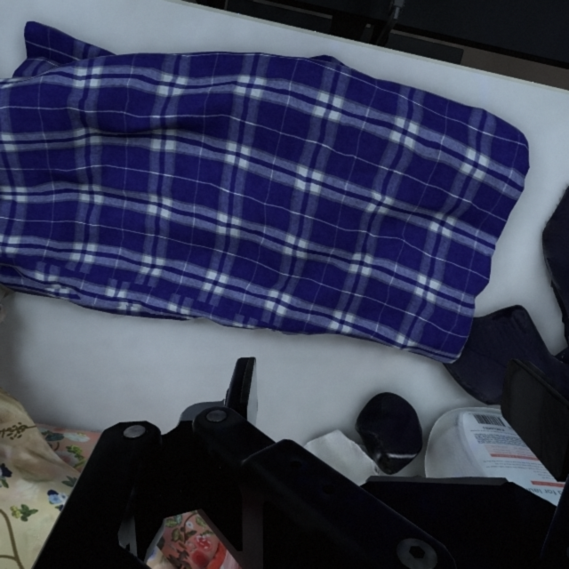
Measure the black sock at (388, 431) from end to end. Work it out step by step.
True size: about 7.0 cm
Endpoints: (366, 449), (415, 411)
Apparent size = sqrt((415 - 366)^2 + (449 - 411)^2) = 62 px
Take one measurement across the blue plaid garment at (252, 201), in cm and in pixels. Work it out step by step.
True size: about 26.5 cm
Endpoints: (234, 327), (275, 54)
Apparent size = sqrt((275 - 234)^2 + (327 - 54)^2) = 276 px
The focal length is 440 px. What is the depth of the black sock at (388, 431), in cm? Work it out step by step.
Depth = focal length * true size / apparent size = 440 * 7.0 / 62 = 49.7 cm
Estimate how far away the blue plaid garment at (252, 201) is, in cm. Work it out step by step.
Depth = focal length * true size / apparent size = 440 * 26.5 / 276 = 42.2 cm
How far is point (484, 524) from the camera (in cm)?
8.0
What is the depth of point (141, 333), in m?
0.506
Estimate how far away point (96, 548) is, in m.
0.071
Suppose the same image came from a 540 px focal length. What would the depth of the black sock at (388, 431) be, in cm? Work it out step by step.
Depth = focal length * true size / apparent size = 540 * 7.0 / 62 = 61.0 cm
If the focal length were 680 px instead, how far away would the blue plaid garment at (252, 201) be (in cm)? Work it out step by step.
Depth = focal length * true size / apparent size = 680 * 26.5 / 276 = 65.3 cm
